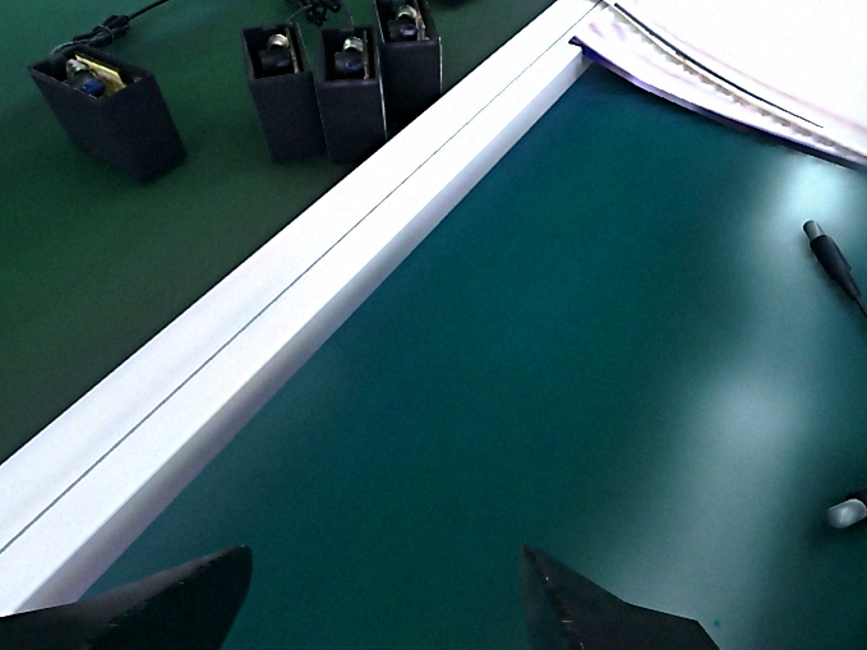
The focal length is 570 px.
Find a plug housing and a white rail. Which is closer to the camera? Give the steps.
Plug housing: at (127, 123), depth: about 22.9 cm
White rail: at (15, 552), depth: about 13.7 cm
Compare the depths: 13.7 < 22.9
Closer: white rail
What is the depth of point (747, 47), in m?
0.307
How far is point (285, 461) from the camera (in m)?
0.169
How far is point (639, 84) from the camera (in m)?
0.290
